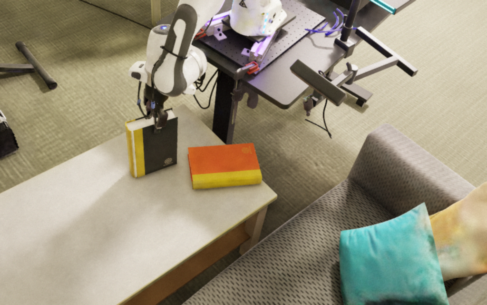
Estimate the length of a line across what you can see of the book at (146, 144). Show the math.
Physical span ≈ 16.9 cm
Opposite edges: (128, 150), (177, 135)
Apparent span = sqrt((177 - 128)^2 + (150 - 135)^2) = 51 px
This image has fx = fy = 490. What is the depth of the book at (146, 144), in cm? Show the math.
Depth = focal length * physical span / apparent span = 490 * 16.9 / 51 = 162.4 cm
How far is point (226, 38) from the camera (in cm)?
175.4
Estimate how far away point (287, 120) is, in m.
2.583
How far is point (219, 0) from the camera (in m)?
1.199
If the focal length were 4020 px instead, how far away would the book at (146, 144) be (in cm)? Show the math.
Depth = focal length * physical span / apparent span = 4020 * 16.9 / 51 = 1332.1 cm
